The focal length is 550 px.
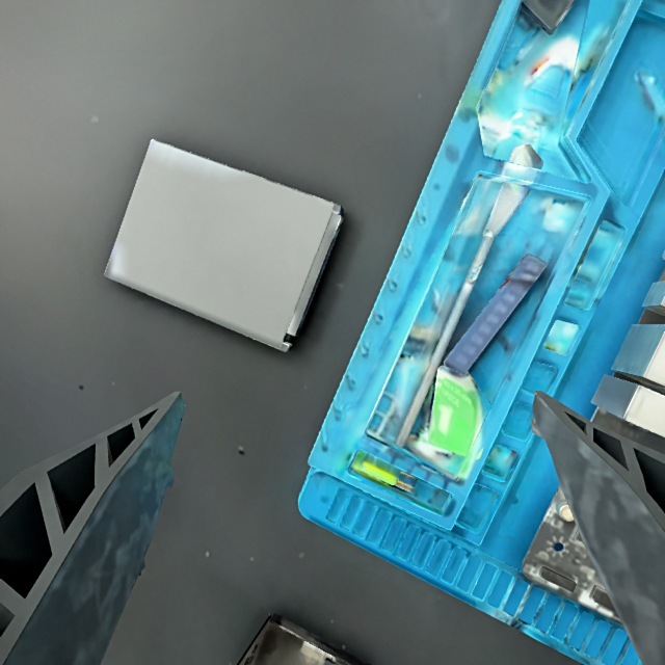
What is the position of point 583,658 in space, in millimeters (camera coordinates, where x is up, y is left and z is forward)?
(-134, -103, 227)

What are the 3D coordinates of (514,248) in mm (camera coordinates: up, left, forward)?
(35, -77, 233)

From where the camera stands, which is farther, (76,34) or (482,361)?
(76,34)

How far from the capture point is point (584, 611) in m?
0.227

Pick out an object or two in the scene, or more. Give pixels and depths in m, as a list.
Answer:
- yellow rod (369, 463): 0.240 m
- green sachet (458, 428): 0.234 m

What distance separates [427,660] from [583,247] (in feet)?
0.621

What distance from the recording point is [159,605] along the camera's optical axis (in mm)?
272

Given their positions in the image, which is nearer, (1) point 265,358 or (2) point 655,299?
(2) point 655,299

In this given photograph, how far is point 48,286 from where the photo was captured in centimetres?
28.4

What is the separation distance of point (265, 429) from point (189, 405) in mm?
40

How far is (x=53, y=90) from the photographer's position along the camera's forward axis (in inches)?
11.13

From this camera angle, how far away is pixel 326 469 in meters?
0.242

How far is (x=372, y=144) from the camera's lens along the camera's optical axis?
248mm

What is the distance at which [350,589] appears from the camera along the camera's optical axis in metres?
0.251

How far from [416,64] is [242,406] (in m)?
0.173

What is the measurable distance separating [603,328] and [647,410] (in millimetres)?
56

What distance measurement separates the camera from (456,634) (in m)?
0.241

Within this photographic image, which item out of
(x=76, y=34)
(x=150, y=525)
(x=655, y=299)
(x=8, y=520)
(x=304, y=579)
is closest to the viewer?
(x=8, y=520)
